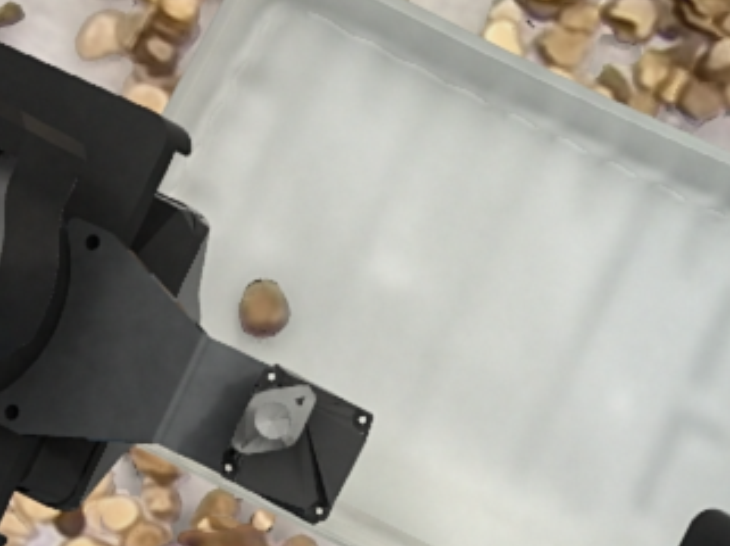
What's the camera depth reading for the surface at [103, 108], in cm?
100.4
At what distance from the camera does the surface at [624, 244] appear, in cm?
114.9
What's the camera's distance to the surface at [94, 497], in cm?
120.5
